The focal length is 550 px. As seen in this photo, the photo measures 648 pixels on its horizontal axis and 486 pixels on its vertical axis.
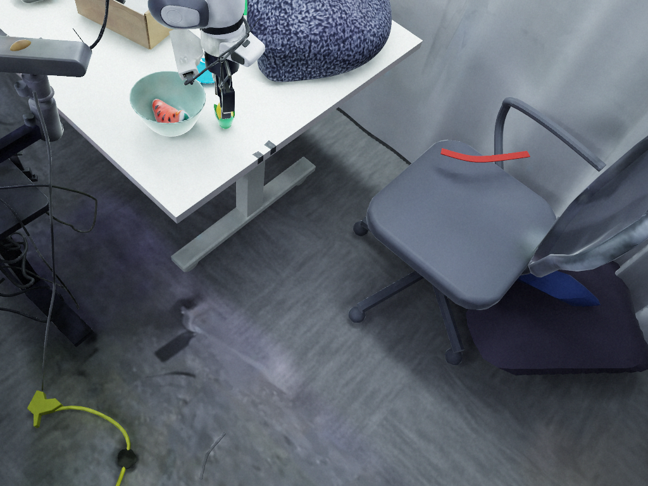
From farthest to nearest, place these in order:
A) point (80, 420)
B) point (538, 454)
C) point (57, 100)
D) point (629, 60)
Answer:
point (538, 454) → point (80, 420) → point (629, 60) → point (57, 100)

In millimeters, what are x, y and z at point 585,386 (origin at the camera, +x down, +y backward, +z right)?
(509, -1941, 929)

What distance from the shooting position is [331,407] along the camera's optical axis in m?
1.79

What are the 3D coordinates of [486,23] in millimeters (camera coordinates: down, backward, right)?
(-682, -1701, 505)

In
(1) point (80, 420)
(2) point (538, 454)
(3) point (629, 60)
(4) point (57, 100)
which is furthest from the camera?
(2) point (538, 454)

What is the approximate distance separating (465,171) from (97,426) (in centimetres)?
139.2

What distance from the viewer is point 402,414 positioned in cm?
180.3

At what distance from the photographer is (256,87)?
4.644 feet

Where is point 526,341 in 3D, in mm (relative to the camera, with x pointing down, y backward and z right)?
(313, -1742, 646)

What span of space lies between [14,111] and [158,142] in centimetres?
133.1

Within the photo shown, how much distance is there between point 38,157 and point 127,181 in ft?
1.19

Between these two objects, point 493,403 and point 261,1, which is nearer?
point 261,1

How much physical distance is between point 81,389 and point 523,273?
1409 millimetres

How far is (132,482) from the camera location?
1.60m

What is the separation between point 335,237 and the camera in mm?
2125

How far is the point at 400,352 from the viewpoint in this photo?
1.92 metres

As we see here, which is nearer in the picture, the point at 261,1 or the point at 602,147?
the point at 261,1

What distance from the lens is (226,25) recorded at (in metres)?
1.05

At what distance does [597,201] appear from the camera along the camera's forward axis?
5.056 feet

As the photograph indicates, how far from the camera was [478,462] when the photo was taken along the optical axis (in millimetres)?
1756

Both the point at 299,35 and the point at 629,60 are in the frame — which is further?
the point at 629,60

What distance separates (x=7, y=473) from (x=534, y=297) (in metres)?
1.69

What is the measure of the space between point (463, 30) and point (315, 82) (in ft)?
2.08
